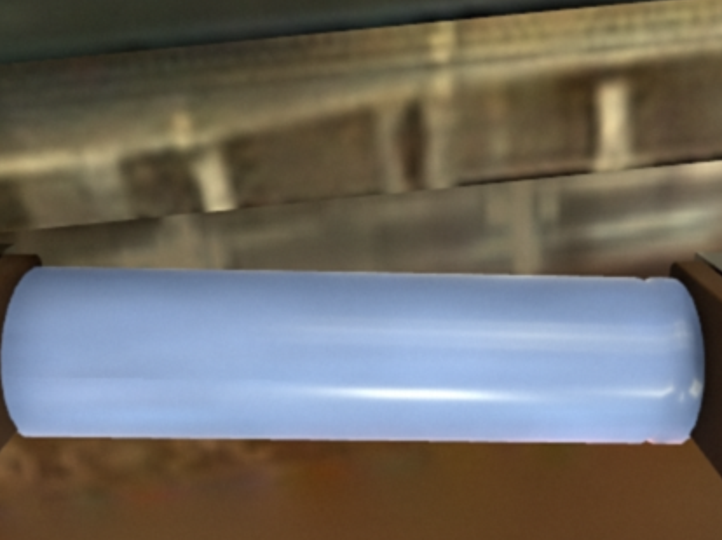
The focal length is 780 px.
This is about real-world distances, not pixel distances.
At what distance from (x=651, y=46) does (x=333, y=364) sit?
44 mm

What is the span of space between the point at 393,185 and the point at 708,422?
0.038 metres

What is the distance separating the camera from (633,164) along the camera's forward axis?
79 mm

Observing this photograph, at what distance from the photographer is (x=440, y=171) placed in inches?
3.15

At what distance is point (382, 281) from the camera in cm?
7.7

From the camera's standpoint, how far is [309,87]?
78 mm

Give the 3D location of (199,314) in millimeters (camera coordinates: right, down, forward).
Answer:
(-15, 4, 74)

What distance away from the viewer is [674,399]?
2.87 inches

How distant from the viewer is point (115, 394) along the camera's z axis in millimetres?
73

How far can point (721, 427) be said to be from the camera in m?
0.068

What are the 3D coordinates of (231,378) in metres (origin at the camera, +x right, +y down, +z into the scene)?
(-0.012, 0.010, 0.073)

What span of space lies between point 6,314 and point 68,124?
2.0 centimetres

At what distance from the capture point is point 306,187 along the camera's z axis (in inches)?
3.18

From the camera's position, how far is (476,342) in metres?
0.073

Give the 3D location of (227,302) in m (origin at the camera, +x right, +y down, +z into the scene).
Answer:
(-0.013, 0.003, 0.075)

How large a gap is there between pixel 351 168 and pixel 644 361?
3.4cm

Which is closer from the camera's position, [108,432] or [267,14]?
[267,14]
